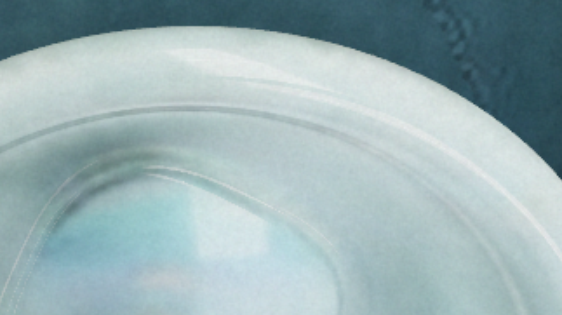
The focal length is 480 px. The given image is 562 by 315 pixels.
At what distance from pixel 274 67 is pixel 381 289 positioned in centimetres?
15.0

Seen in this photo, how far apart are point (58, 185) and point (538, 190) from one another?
0.526ft

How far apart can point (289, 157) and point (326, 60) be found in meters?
0.073

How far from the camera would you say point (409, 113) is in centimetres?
11.5

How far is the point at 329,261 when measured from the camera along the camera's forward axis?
22.9 centimetres

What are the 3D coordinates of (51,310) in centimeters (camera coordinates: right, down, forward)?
(-10.5, 6.9, 19.8)

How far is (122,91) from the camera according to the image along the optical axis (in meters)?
0.099

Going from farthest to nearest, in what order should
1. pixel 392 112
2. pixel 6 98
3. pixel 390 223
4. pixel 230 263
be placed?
1. pixel 230 263
2. pixel 390 223
3. pixel 392 112
4. pixel 6 98

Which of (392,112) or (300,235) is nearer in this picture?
(392,112)

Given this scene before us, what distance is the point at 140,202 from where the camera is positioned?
7.83 inches

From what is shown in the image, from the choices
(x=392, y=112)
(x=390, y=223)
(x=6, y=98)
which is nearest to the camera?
(x=6, y=98)

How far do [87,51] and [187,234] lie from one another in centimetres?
12.3

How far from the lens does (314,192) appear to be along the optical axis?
7.92 inches

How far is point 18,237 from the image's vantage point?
188mm

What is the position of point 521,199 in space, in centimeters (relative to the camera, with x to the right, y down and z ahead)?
(5.1, 1.1, 12.7)

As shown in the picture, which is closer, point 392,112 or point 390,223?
point 392,112

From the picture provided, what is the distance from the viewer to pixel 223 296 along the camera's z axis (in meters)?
0.217

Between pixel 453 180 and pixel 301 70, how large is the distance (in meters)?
0.047

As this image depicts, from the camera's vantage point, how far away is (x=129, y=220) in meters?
0.199

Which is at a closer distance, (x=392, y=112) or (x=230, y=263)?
(x=392, y=112)

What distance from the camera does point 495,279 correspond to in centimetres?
15.9

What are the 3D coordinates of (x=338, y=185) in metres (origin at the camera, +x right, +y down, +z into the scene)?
(0.019, 0.011, 0.186)

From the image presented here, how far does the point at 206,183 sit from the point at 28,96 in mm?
117
